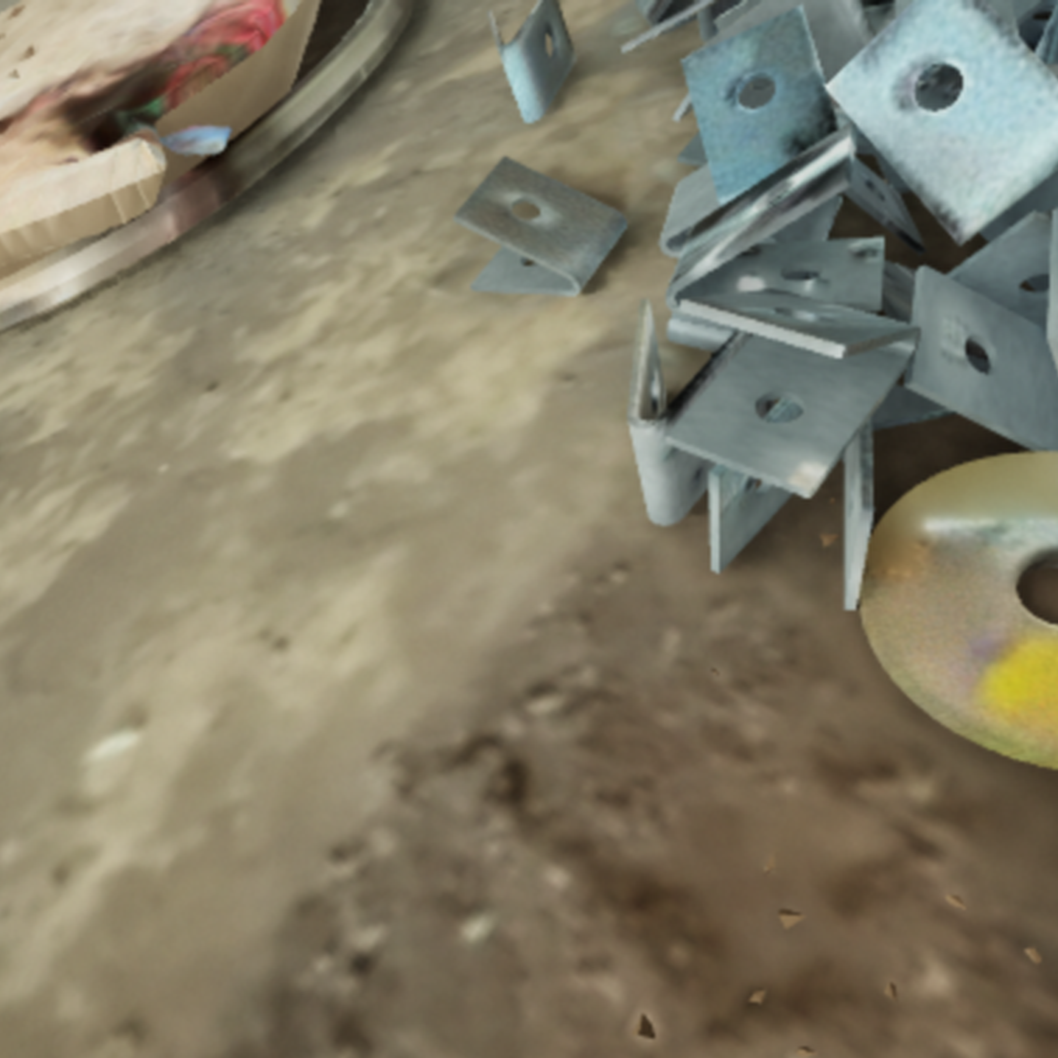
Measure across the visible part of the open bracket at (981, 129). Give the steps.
Real size ≈ 4.2 cm
Endpoints: (890, 22), (1032, 189)
Size in the image = √((1032 - 890)² + (189 - 22)²) = 219 px
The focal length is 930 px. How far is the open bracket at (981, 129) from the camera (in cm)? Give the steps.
Distance from the camera = focal length · real size / size in the image = 930 · 4.2 / 219 = 17.8 cm
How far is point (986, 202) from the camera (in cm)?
17.8
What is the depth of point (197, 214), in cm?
41.2
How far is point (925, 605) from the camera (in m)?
0.171
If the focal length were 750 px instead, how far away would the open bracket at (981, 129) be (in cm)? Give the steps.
Distance from the camera = focal length · real size / size in the image = 750 · 4.2 / 219 = 14.4 cm
